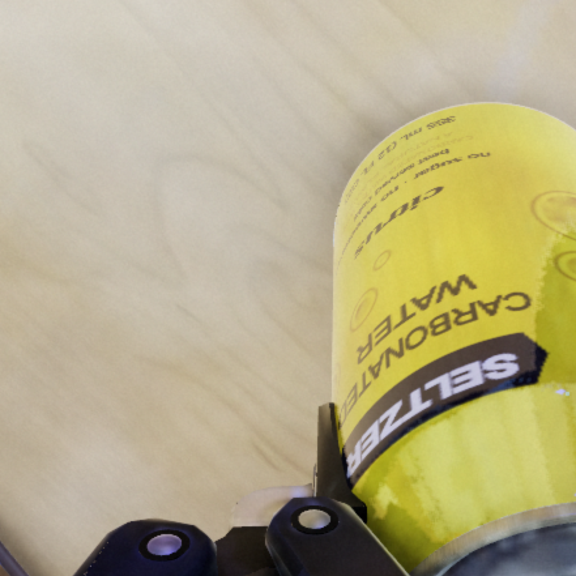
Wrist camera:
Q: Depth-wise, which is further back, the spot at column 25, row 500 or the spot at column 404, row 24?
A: the spot at column 25, row 500
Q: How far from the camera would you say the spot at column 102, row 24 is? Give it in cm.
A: 22.2 cm
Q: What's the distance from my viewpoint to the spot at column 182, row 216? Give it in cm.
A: 24.7 cm
